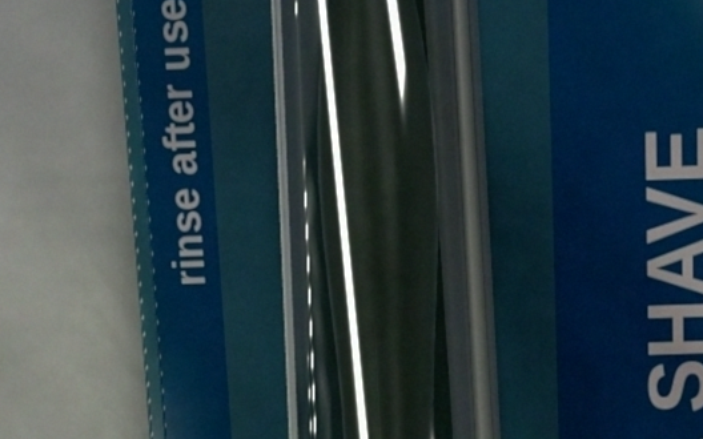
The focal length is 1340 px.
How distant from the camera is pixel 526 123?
19.4cm

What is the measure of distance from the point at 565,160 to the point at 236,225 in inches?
1.95

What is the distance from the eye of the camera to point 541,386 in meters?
0.200

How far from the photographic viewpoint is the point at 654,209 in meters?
0.194

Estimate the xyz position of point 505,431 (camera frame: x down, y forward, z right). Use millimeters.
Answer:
(32, 202, 23)

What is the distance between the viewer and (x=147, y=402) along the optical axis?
208 millimetres

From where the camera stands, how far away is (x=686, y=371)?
0.198 meters

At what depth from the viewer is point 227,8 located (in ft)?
0.641

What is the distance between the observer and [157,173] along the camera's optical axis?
0.658ft

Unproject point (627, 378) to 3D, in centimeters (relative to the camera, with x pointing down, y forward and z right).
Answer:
(2.4, 19.9, 4.1)

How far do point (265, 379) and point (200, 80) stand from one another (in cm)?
4.6

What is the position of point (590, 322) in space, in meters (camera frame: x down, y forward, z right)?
(0.015, 0.198, 0.036)

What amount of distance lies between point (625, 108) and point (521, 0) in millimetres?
22

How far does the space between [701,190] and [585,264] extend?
0.066ft

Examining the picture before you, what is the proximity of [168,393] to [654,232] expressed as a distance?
0.253 ft

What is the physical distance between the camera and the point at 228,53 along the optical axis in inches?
7.73

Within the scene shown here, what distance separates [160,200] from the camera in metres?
0.201
